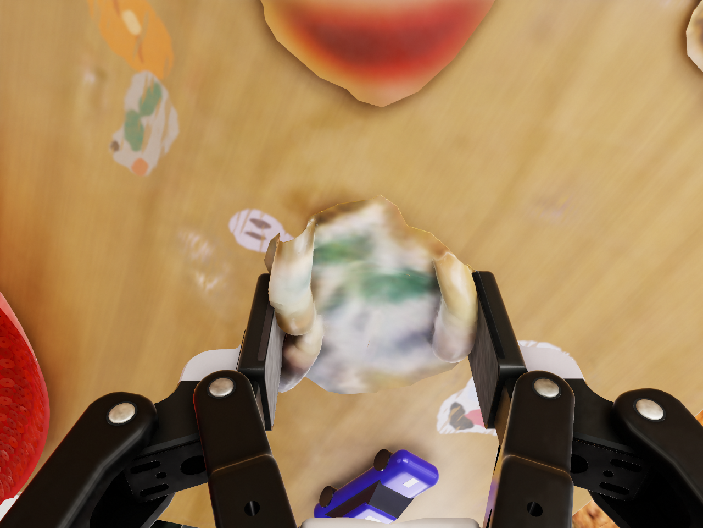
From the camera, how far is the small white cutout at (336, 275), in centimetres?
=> Around 14.5 centimetres
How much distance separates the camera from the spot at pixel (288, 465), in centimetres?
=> Around 25.6 centimetres
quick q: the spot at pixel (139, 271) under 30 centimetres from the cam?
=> Yes
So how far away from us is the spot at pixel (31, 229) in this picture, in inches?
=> Around 7.0 inches
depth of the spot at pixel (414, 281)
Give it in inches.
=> Around 5.8 inches
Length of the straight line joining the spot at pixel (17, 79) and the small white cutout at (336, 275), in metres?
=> Around 0.103 metres
